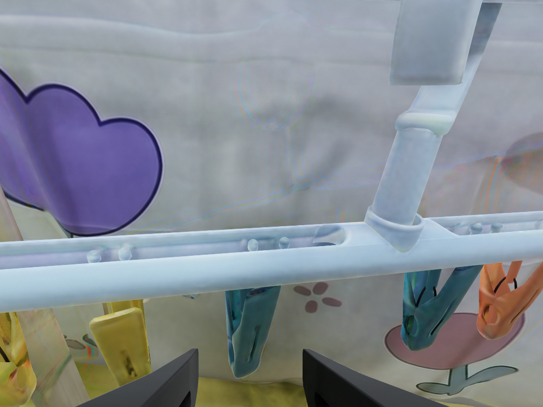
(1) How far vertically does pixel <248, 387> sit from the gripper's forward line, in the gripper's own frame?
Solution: Nudge it 22.0 centimeters down.
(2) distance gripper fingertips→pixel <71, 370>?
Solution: The fingertips are 17.9 centimeters from pixel <71, 370>.
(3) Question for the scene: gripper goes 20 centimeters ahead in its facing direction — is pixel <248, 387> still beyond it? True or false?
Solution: True
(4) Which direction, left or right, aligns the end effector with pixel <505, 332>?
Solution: The answer is right.
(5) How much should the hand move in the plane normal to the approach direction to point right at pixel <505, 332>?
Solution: Move 15.3 centimeters right and 1.2 centimeters down.
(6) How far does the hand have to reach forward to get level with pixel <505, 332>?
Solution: 4.6 centimeters ahead.
